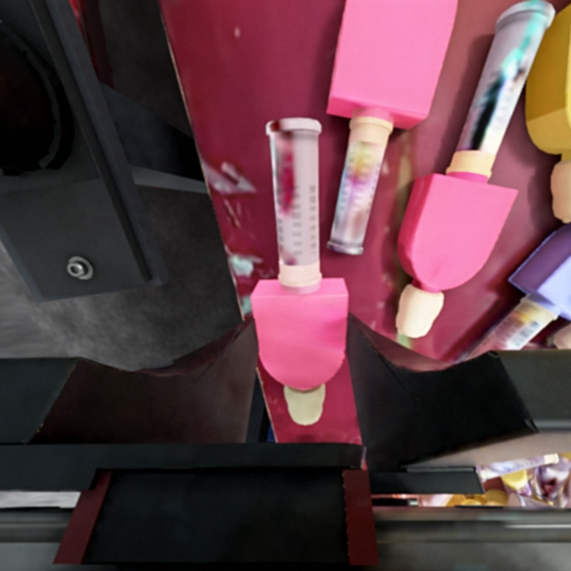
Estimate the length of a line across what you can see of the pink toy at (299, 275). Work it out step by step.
Actual size ≈ 16.5 cm
Endpoints: (299, 118), (299, 424)
Size in the image = 424 - 118 = 306 px
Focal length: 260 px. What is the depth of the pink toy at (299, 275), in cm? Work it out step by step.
Distance = focal length × actual size / size in the image = 260 × 16.5 / 306 = 14.0 cm
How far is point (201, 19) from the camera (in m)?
0.135
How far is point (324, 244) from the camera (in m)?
0.180
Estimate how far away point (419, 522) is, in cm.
3.0
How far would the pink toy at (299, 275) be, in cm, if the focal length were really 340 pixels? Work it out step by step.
Distance = focal length × actual size / size in the image = 340 × 16.5 / 306 = 18.3 cm
